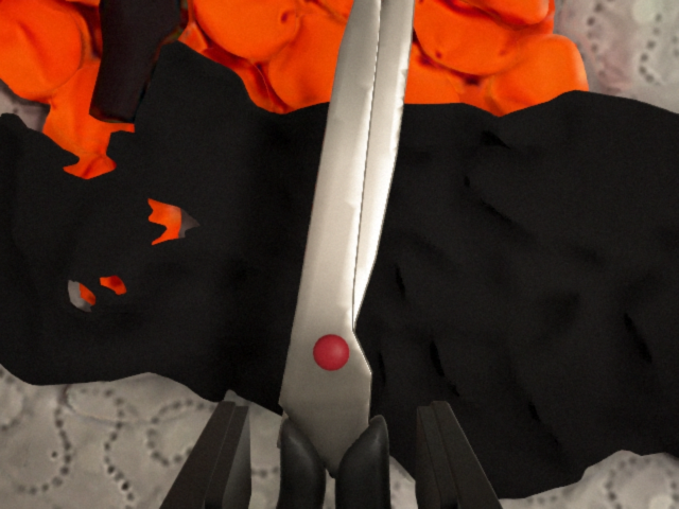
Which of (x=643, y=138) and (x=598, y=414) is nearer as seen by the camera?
(x=643, y=138)

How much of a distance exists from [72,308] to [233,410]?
0.272 ft

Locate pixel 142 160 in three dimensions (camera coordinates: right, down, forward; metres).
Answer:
(-0.058, -0.028, 0.220)

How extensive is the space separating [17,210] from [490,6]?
151 millimetres

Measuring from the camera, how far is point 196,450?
14.6 centimetres

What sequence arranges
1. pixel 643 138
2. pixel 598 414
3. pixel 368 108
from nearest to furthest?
pixel 368 108 → pixel 643 138 → pixel 598 414

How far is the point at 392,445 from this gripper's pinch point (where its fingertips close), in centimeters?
5.6

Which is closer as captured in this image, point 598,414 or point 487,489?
point 487,489

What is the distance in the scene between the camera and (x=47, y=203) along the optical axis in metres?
0.224

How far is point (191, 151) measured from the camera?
0.218 m

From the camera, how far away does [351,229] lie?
16.2 centimetres

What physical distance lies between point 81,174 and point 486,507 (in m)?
0.161

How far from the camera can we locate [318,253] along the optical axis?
162 millimetres

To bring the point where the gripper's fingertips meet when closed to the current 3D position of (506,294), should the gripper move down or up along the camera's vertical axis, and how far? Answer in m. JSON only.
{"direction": "up", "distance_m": 0.034}

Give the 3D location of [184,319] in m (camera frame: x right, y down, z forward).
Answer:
(-0.047, 0.020, 0.224)

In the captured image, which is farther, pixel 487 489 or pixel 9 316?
pixel 9 316

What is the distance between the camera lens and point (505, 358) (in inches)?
8.51

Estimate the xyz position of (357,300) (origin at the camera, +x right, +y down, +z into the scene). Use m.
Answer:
(0.004, 0.010, 0.164)

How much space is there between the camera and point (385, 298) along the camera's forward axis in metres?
0.218

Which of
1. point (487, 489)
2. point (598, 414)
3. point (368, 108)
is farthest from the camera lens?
point (598, 414)

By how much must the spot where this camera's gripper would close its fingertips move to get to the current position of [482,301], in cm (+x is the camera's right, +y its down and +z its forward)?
(4.2, -3.2, 3.9)

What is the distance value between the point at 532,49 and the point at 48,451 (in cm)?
19.1

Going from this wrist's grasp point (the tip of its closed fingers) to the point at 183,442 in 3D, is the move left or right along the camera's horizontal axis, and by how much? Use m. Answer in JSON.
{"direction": "left", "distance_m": 0.048}

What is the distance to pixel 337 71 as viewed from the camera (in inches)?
6.33

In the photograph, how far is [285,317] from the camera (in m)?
0.220

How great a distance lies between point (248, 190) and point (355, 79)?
67mm
